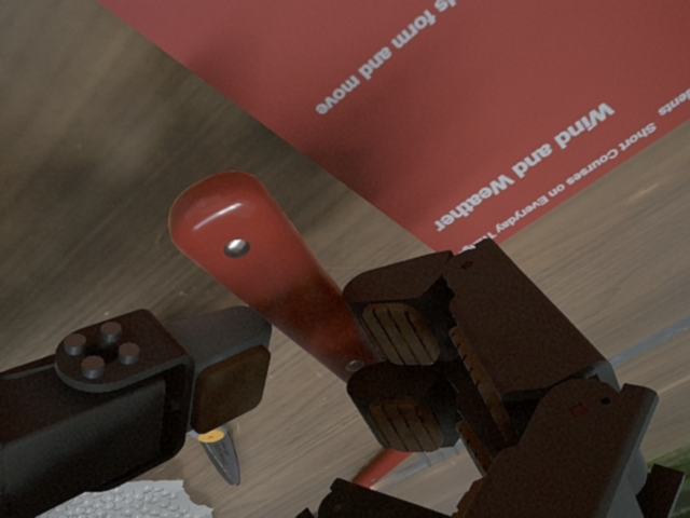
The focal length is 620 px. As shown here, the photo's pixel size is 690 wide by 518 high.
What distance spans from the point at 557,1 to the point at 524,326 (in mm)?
100

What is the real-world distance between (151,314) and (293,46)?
7.5 centimetres

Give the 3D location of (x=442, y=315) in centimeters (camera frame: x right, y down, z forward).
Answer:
(2.1, 1.2, 13.4)

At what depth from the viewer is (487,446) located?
12.3 centimetres

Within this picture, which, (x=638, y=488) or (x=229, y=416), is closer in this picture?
(x=638, y=488)

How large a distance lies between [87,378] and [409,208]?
0.412 ft

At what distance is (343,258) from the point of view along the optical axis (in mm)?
276

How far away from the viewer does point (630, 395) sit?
85 mm

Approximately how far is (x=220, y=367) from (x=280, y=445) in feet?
0.971

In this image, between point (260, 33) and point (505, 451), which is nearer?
point (505, 451)

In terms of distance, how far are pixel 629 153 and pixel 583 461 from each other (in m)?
0.161

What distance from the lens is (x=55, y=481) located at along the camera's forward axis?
113 mm

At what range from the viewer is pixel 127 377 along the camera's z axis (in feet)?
0.371

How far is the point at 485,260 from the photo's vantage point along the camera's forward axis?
0.415ft

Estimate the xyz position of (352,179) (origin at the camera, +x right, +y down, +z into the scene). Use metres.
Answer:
(0.002, -0.025, 0.193)

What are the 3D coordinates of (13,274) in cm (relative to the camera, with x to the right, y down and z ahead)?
(-12.8, 0.6, 23.8)

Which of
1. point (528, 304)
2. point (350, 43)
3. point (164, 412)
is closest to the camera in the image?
point (528, 304)

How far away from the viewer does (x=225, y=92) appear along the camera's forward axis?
0.524 feet

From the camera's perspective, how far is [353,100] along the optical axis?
0.171 meters

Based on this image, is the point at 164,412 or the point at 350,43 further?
the point at 350,43

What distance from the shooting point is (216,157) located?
21.7 centimetres

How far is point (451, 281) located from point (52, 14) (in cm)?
13.1

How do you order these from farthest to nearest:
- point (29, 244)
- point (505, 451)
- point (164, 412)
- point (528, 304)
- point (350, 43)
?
point (29, 244), point (350, 43), point (164, 412), point (528, 304), point (505, 451)
